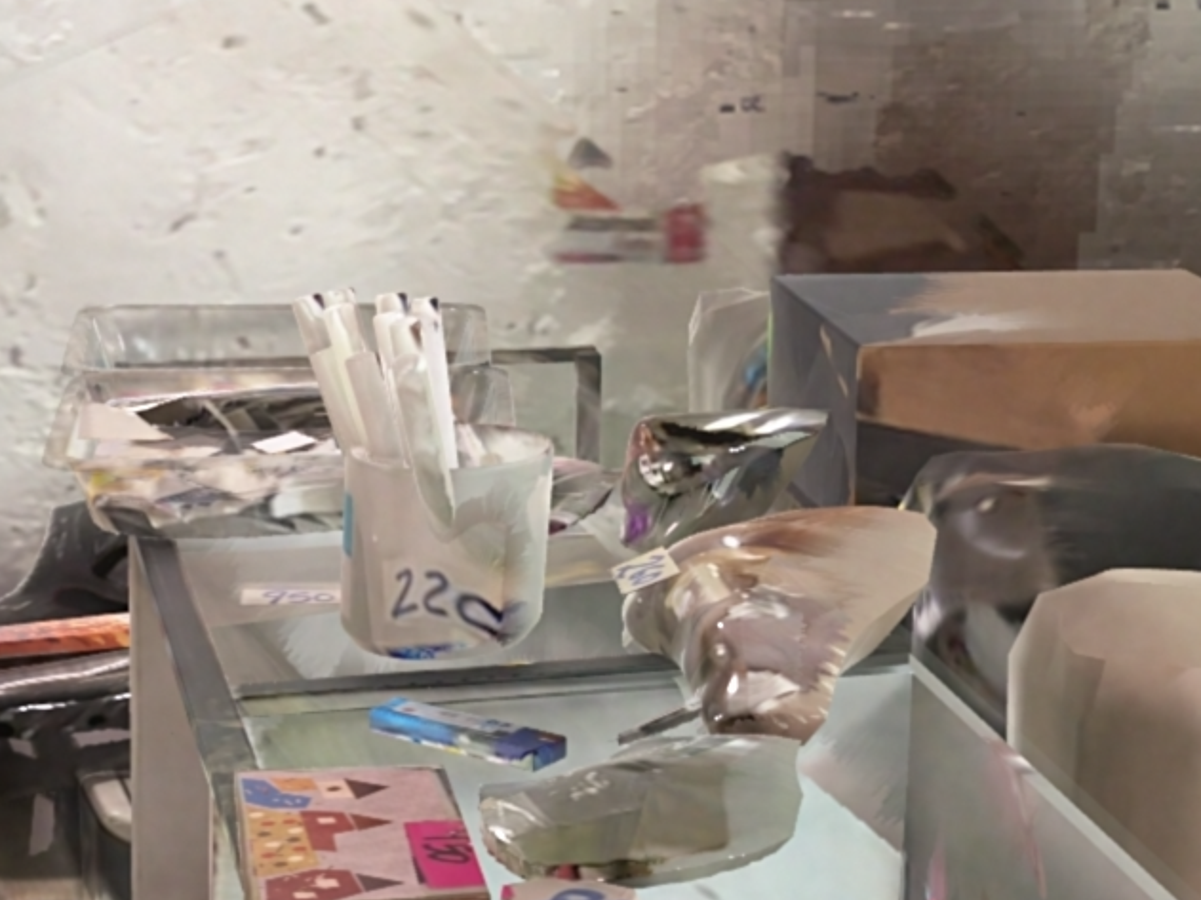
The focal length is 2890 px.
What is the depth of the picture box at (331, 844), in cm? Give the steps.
Physical size ≈ 7.4 cm
Edge pixels: (240, 850), (470, 835)
Size in pixels = √((470 − 240)² + (850 − 835)²) = 230 px
Distance = focal length × physical size / size in pixels = 2890 × 7.4 / 230 = 93.0 cm
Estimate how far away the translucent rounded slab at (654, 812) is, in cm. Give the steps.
Physical size ≈ 10.9 cm
Edge pixels: (479, 828), (803, 799)
Size in pixels = √((803 − 479)² + (828 − 799)²) = 325 px
Distance = focal length × physical size / size in pixels = 2890 × 10.9 / 325 = 96.9 cm
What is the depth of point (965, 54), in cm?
223.1
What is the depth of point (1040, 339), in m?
1.547
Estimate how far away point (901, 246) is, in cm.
225.4
